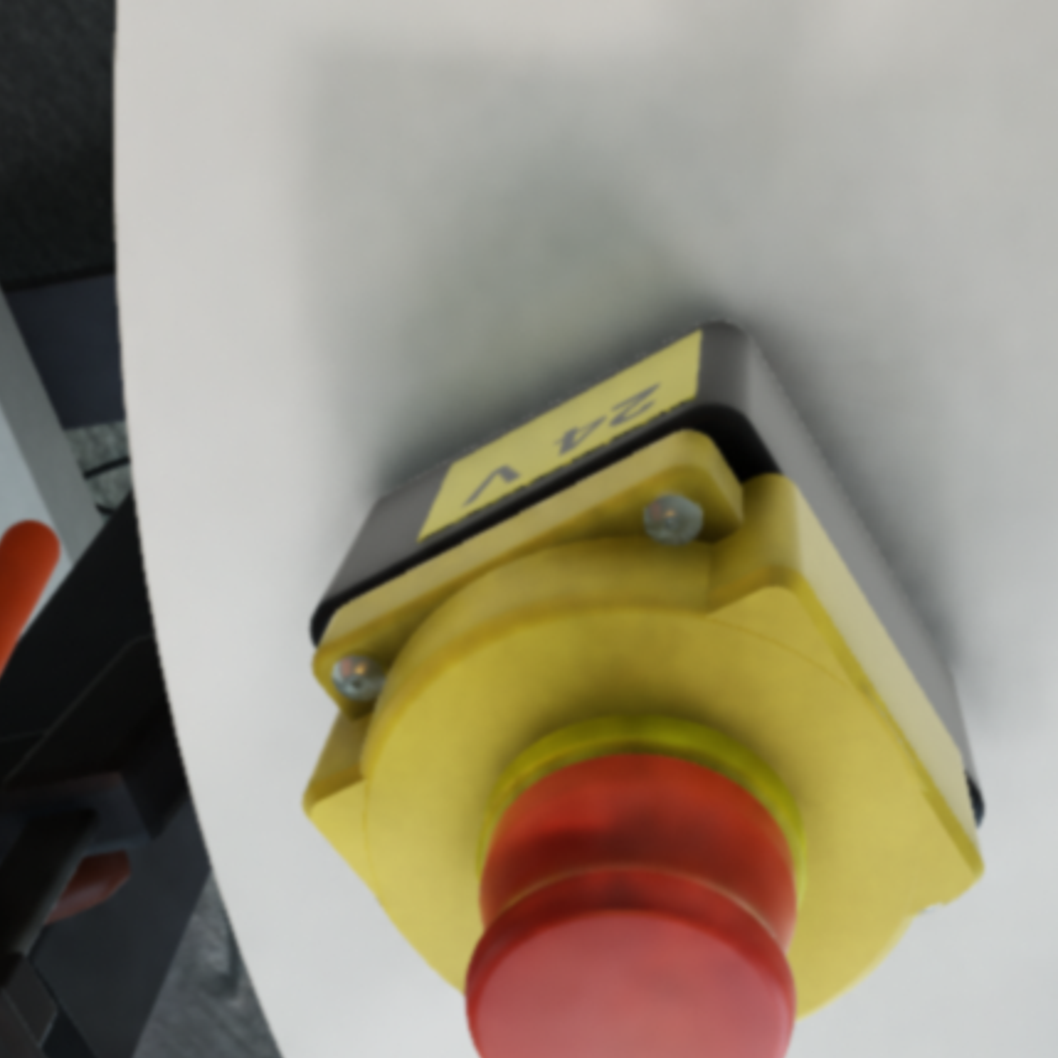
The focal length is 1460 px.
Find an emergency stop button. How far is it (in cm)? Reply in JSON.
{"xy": [553, 763], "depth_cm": 17.2}
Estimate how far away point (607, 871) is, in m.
0.154
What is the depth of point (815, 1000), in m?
0.195
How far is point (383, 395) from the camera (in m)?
0.224
